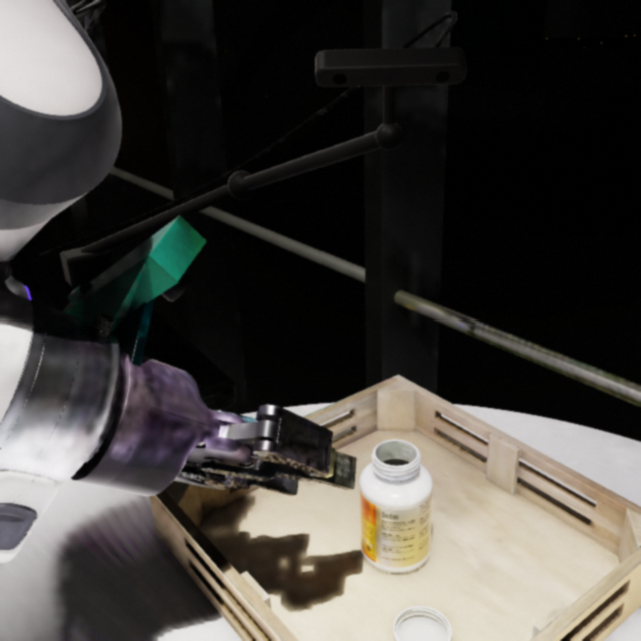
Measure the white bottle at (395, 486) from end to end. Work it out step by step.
Real span ≈ 10.2 cm
Opposite edges: (395, 438), (395, 572)
Apparent span = 572 − 438 = 134 px
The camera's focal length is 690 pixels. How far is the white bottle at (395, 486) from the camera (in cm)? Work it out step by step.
Distance from the camera = focal length × real span / apparent span = 690 × 10.2 / 134 = 52.5 cm
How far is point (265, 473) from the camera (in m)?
0.409
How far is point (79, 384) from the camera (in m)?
0.330
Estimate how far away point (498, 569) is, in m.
0.535
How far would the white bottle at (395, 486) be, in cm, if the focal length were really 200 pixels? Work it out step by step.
Distance from the camera = focal length × real span / apparent span = 200 × 10.2 / 134 = 15.2 cm
